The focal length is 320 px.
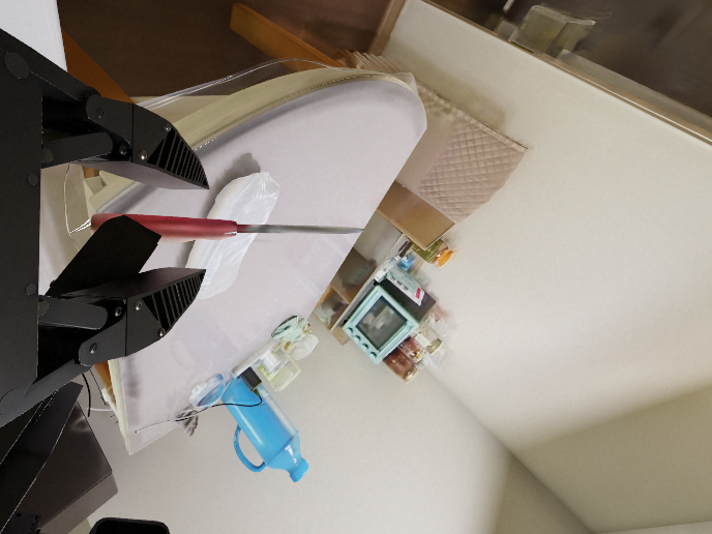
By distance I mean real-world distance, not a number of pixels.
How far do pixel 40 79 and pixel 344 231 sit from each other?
18.3 centimetres

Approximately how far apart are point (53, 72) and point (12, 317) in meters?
0.067

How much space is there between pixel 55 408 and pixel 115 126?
0.166m

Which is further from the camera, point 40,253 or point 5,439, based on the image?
point 40,253

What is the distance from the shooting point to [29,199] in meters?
0.056

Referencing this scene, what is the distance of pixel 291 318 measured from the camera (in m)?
1.062

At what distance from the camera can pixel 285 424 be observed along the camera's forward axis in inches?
42.08

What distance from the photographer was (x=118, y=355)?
105 mm

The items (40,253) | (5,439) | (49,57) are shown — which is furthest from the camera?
(40,253)

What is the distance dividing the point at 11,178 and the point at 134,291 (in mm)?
74

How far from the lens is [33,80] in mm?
52

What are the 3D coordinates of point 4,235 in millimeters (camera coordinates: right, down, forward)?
(-75, -7, 52)

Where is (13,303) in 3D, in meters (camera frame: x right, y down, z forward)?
(-0.075, 0.007, 0.056)

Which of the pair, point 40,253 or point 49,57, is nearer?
point 49,57

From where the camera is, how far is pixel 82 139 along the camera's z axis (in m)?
0.077

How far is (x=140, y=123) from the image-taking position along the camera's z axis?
0.329ft

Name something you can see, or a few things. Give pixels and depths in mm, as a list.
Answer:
- red screwdriver (220, 229): 182 mm
- power strip (268, 358): 1045 mm
- large blue flask (265, 425): 1036 mm

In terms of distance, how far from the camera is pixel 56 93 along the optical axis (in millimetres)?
72
